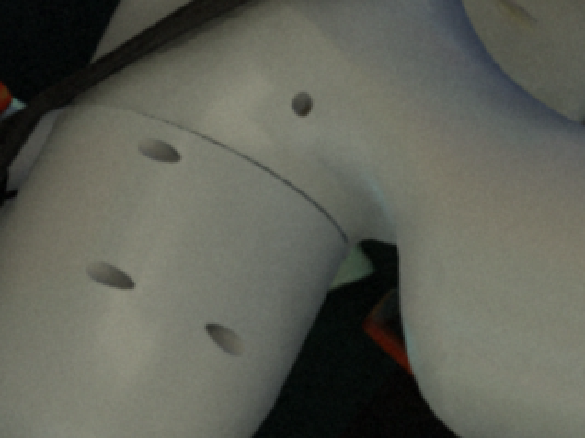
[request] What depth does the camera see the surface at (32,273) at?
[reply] About 1.57 meters
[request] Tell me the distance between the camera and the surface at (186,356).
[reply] About 1.56 meters
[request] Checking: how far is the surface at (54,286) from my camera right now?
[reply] About 1.56 meters
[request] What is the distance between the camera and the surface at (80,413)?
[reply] About 1.55 meters
